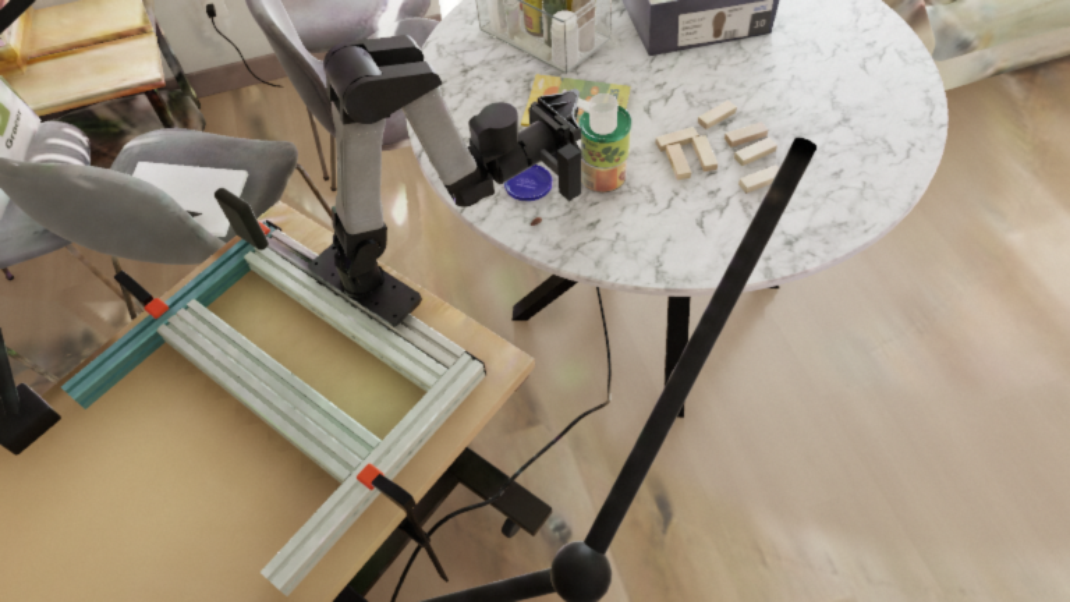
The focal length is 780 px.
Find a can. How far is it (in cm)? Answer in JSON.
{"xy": [603, 158], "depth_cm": 129.5}
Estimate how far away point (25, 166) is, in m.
1.41
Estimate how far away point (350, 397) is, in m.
1.19
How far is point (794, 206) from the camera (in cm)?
132.2
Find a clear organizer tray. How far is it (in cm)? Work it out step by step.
Position in the image: (516, 21)
Endpoints: (493, 36), (609, 36)
Size in pixels = 609 - 493 = 116 px
True size ~ 24.6 cm
Distance = focal length * true size / size in pixels = 780 * 24.6 / 116 = 165.4 cm
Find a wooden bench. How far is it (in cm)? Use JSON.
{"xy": [107, 53], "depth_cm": 220.5}
